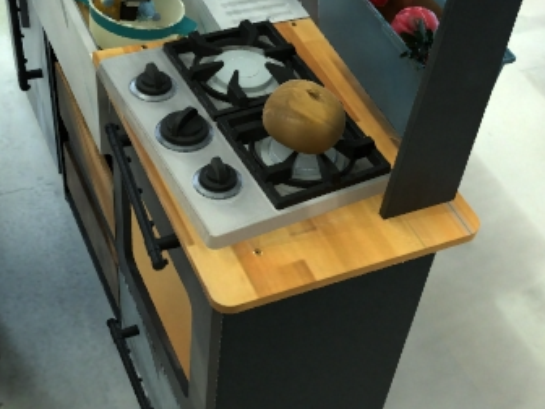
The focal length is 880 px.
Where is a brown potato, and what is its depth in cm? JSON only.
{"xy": [291, 109], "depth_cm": 88.0}
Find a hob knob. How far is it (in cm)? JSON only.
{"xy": [185, 133], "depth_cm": 91.0}
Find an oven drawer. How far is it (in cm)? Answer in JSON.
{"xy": [151, 364], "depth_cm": 124.3}
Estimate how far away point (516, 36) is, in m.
2.264
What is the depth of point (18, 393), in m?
1.339
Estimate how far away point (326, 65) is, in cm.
108.0
